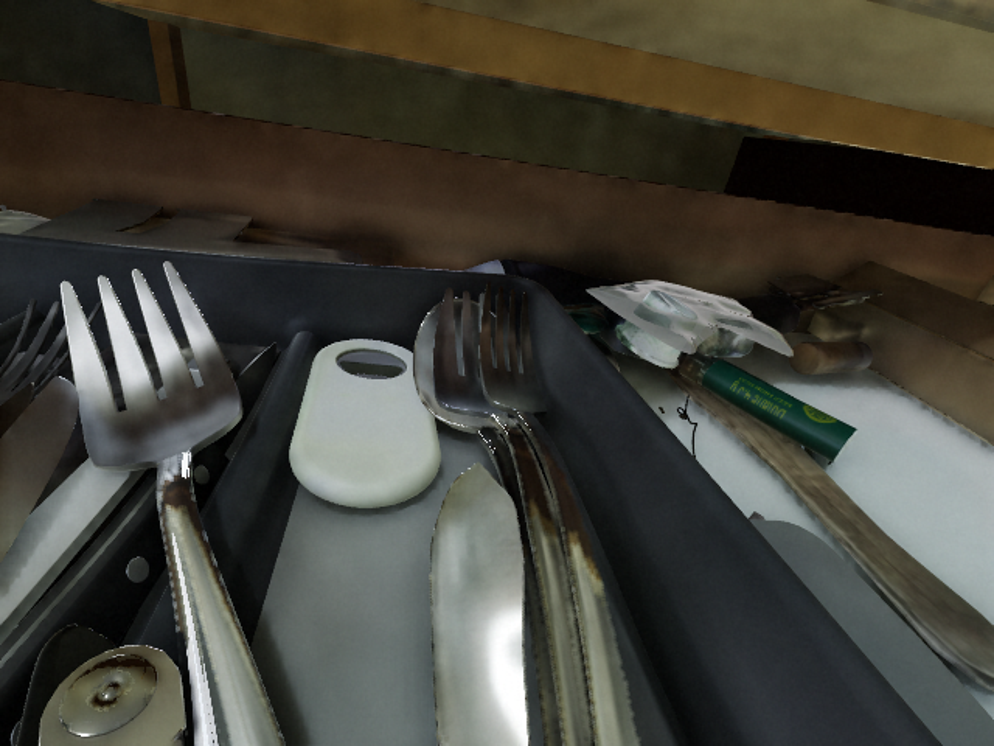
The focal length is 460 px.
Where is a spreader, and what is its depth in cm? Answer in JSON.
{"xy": [474, 558], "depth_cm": 11.0}
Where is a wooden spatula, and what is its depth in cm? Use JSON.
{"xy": [960, 636], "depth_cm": 13.9}
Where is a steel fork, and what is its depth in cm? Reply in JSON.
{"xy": [199, 605], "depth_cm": 9.0}
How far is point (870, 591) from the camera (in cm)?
14.6
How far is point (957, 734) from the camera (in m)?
0.110
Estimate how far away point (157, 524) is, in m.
0.111
